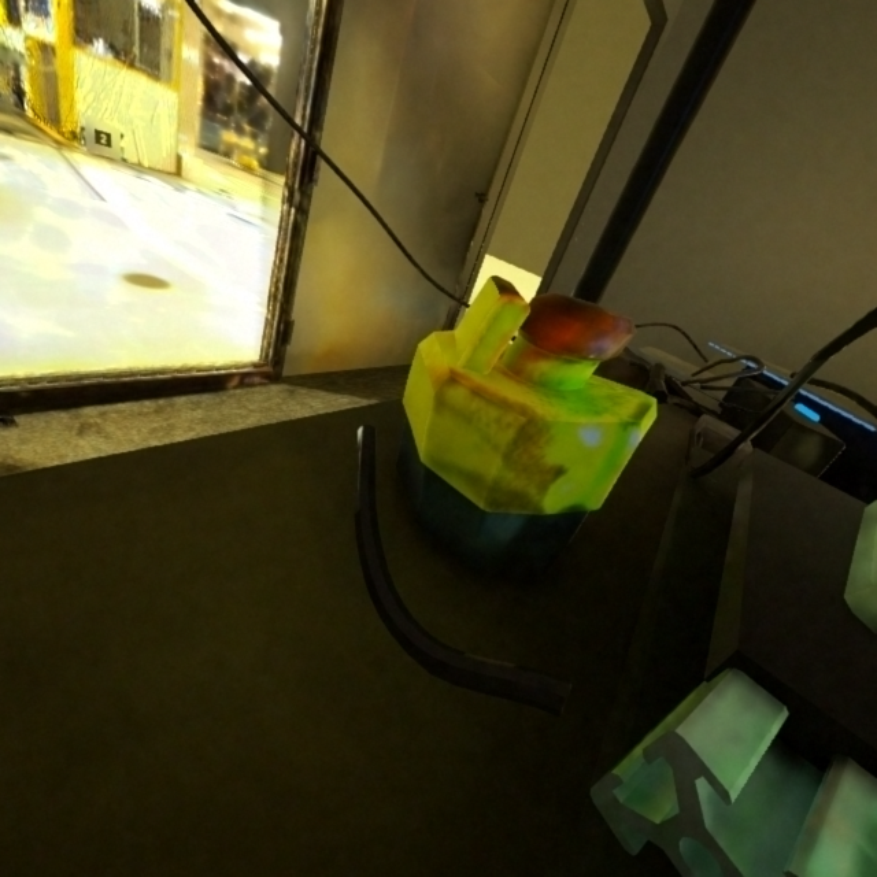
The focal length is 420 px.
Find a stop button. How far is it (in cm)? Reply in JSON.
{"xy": [554, 444], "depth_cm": 11.4}
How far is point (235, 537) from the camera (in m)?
0.122
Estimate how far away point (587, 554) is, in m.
0.174
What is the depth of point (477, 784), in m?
0.090
